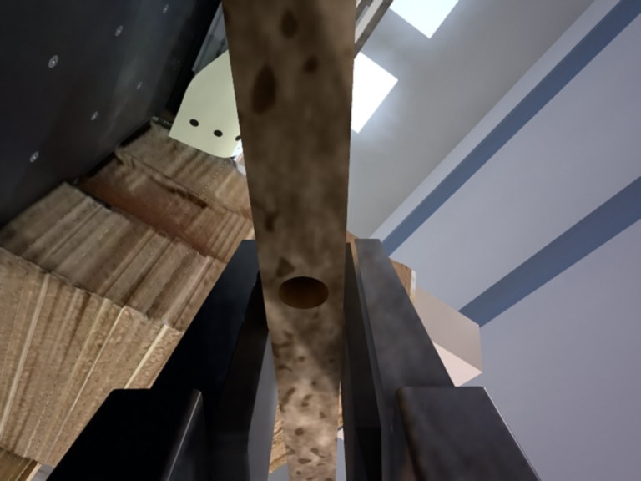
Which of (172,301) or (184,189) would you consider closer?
(172,301)

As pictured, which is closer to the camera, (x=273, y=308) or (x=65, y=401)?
(x=273, y=308)

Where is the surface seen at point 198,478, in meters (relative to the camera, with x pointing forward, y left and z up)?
(0.033, 0.009, -0.017)

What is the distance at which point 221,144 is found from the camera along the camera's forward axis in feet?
1.769

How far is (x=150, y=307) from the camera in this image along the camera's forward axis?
380 millimetres

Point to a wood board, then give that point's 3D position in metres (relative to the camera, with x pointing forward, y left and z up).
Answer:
[277, 79], at (0.032, 0.003, 0.011)

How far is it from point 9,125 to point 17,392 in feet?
1.087

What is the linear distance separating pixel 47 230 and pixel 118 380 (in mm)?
156

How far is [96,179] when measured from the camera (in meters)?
0.464

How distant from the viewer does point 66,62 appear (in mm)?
304

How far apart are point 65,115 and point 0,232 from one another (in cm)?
10.2

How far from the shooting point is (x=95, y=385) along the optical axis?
45.3 cm

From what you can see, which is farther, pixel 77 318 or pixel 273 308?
pixel 77 318

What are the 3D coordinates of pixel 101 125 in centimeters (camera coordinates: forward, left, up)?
(42.5, 20.0, 10.5)

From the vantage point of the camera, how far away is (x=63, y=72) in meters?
0.307

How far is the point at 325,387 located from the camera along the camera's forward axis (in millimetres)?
61

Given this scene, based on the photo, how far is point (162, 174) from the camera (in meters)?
0.515

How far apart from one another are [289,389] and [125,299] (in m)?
0.347
